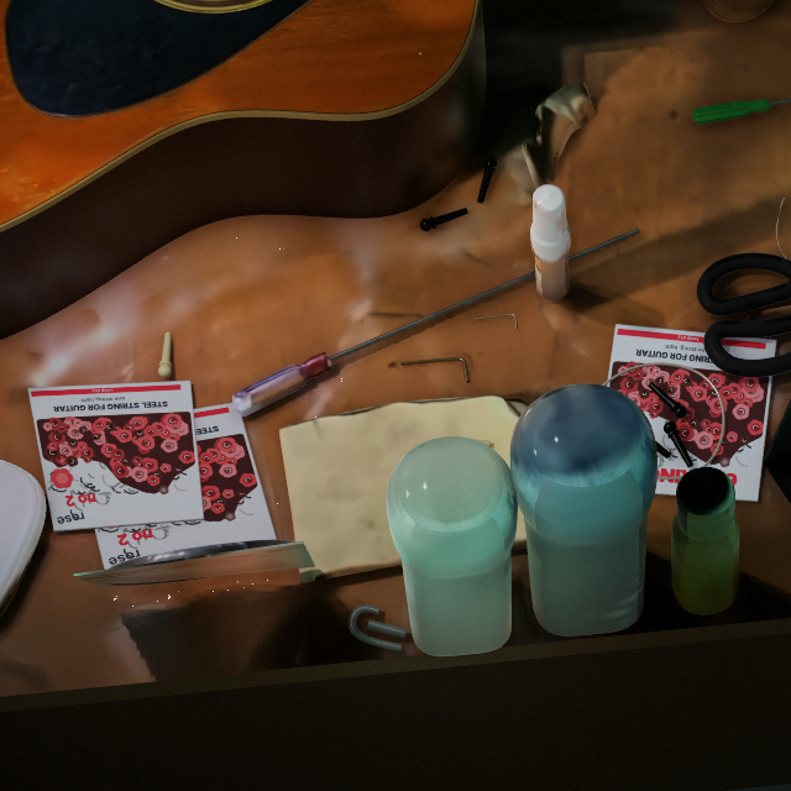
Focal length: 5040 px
the black scissors near column 786, row 323 to the small bottle near column 712, row 583 dist (meters): 0.19
distance from the string package near column 257, row 550 to the large translucent bottle near column 597, row 513 (meters): 0.18
